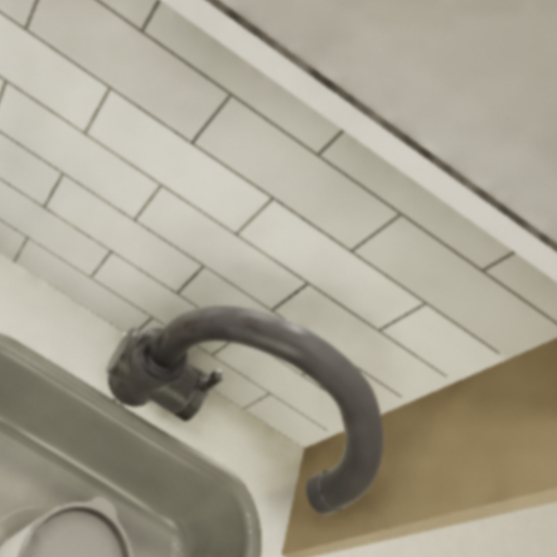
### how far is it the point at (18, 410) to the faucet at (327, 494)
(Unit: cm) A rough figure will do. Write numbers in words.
Twenty-one centimetres

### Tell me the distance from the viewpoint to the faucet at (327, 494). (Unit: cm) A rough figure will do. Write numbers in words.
Thirty-eight centimetres

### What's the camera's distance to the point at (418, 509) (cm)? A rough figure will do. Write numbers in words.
Thirty-six centimetres

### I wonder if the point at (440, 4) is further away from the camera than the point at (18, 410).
No

